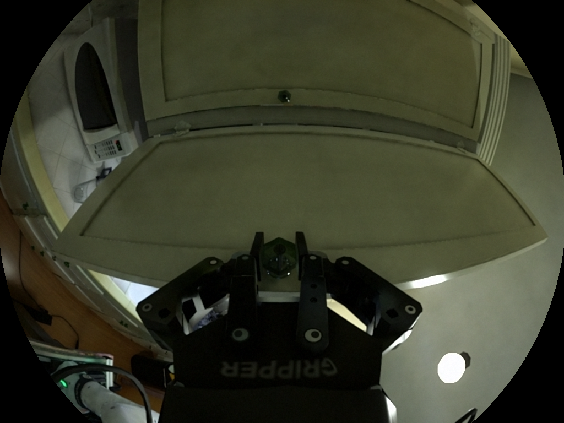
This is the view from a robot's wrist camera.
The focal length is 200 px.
Estimate depth: the drawer @ (x=77, y=271). Tell me briefly.

About 18.4 in.

Could you check which is nearer to the camera, the spot at (x=426, y=326) or the spot at (x=183, y=156)? Answer in a sentence.

It's the spot at (x=183, y=156).

Is the spot at (x=413, y=261) at a shallower depth than the spot at (x=264, y=172)?

Yes

